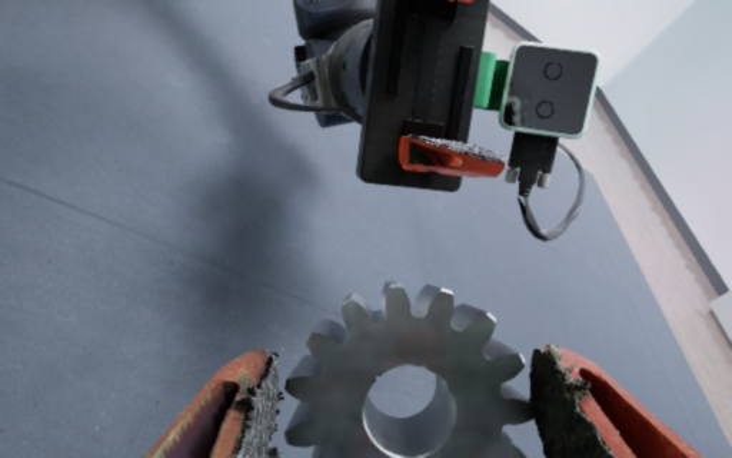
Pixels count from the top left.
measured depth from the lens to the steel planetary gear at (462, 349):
0.09 metres
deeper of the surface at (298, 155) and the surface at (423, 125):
the surface at (298, 155)
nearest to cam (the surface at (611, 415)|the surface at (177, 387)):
the surface at (611, 415)
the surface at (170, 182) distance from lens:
0.38 metres
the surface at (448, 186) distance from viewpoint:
0.27 metres
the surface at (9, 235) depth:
0.29 metres
